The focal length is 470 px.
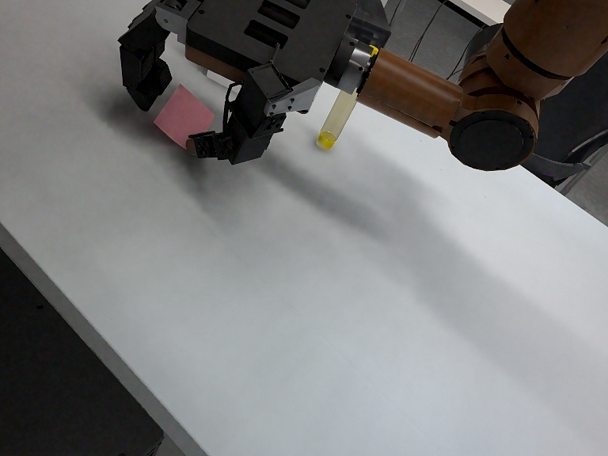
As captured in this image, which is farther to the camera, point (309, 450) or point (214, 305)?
point (214, 305)

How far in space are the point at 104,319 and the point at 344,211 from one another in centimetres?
28.4

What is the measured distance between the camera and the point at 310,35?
1.346 ft

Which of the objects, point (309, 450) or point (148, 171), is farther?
point (148, 171)

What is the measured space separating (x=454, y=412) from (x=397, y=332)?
0.078 meters

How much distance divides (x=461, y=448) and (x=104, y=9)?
66.7 cm

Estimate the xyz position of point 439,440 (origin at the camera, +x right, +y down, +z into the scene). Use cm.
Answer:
(10.3, 16.1, 35.7)

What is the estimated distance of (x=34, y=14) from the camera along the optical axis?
55.9cm

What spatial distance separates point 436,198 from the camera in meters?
0.631

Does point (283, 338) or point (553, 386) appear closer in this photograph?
point (283, 338)

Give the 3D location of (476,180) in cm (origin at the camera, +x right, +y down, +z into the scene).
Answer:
(26.4, -7.2, 72.2)

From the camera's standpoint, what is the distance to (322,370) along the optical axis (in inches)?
14.18

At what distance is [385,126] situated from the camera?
2.403 feet

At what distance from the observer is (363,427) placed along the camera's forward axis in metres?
0.340

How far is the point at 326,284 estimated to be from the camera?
429 mm

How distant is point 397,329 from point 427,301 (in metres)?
0.062

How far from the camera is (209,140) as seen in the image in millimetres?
439

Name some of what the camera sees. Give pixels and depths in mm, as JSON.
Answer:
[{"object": "pink card", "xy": [177, 110], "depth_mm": 496}]
